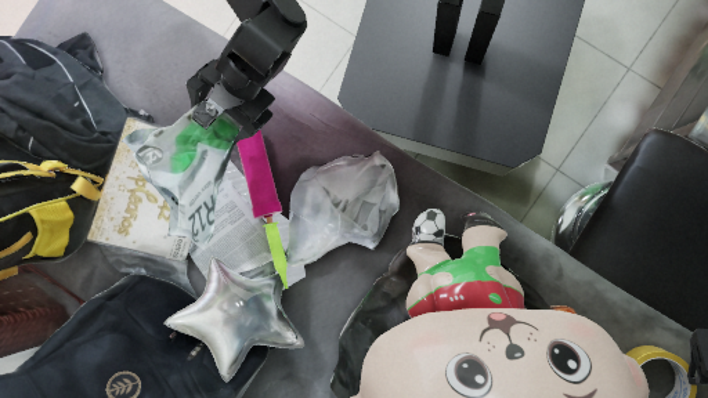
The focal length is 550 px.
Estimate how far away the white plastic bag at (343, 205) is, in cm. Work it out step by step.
Real size ≈ 19.8 cm
Endpoints: (289, 217), (398, 193)
Size in pixels = √((398 - 289)² + (217 - 193)²) = 112 px
Distance from the camera = focal length · real size / size in pixels = 550 · 19.8 / 112 = 97.2 cm
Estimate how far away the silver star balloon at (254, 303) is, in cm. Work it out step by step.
Real size ≈ 16.7 cm
Endpoints: (210, 350), (280, 277)
Size in pixels = √((280 - 210)² + (350 - 277)²) = 101 px
Distance from the camera = focal length · real size / size in pixels = 550 · 16.7 / 101 = 90.9 cm
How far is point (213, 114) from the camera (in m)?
0.736
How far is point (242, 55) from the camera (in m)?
0.745
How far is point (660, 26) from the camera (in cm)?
177.6
